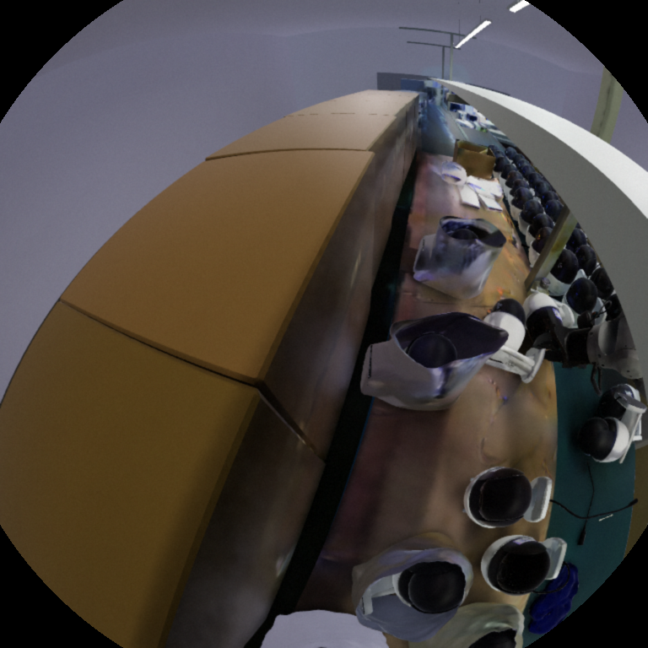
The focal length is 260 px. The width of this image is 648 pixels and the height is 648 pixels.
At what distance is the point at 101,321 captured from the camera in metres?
0.186

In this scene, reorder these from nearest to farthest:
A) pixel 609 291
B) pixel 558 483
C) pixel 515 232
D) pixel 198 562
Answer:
pixel 198 562
pixel 558 483
pixel 609 291
pixel 515 232

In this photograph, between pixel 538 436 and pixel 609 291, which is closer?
pixel 538 436

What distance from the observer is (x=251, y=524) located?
0.148m

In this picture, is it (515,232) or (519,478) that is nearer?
(519,478)

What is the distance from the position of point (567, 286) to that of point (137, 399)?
0.979 m

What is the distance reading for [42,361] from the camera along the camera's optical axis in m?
0.163

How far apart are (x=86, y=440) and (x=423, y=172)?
1.518 m

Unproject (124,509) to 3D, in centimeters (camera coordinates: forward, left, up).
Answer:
(9.3, 11.6, -10.7)

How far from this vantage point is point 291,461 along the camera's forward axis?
0.720ft

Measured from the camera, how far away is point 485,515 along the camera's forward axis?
0.262 m

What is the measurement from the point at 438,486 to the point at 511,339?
1.092 ft

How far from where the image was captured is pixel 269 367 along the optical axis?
0.147 m

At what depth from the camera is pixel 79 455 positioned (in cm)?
11.1

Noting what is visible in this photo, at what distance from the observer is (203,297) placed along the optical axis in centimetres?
18.1

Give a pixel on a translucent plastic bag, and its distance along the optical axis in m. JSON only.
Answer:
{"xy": [463, 257], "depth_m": 0.548}

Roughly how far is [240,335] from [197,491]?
0.313 feet

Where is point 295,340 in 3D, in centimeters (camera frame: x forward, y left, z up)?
(18.0, 1.9, -1.1)
